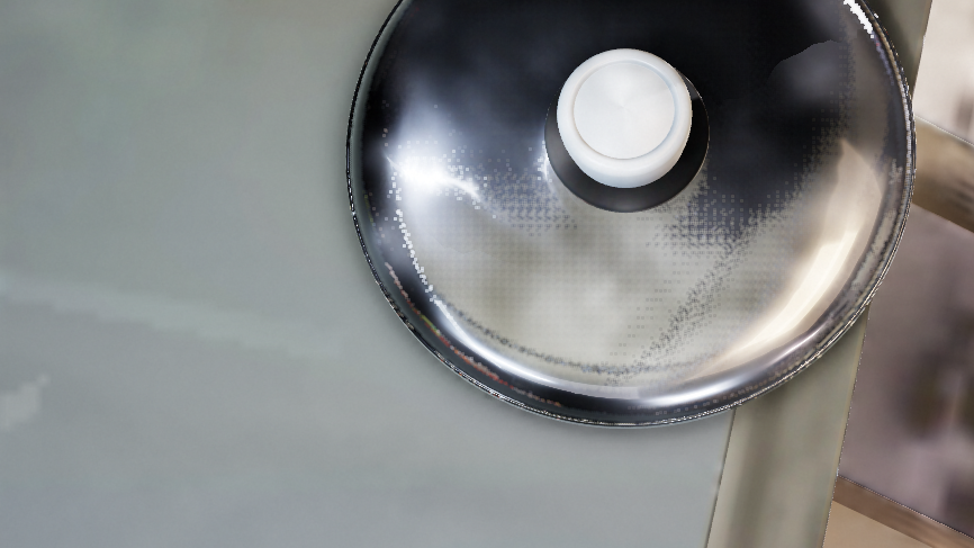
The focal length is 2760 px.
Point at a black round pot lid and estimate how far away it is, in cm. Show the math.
Location: (539, 108)
Endpoints: (347, 189), (912, 189)
Apparent size = 912 − 347 = 565 px
Physical size ≈ 11.4 cm
Depth = focal length × physical size / apparent size = 2760 × 11.4 / 565 = 55.7 cm
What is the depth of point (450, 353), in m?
0.55
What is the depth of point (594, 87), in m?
0.54
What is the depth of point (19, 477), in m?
0.56
